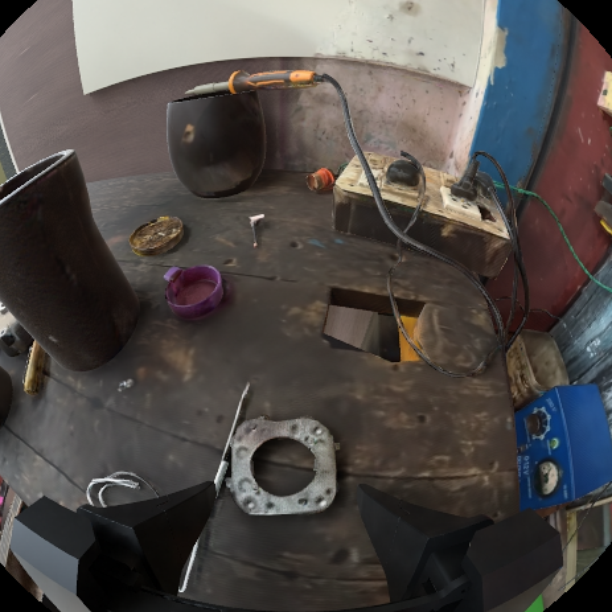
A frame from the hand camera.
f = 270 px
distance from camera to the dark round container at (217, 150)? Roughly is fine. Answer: Around 30 centimetres
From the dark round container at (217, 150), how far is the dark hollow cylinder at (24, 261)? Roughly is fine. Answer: Around 27 centimetres
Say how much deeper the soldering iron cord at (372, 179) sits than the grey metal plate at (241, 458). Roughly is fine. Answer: Around 9 centimetres
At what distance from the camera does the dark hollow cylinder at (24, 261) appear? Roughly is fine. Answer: Around 10 centimetres
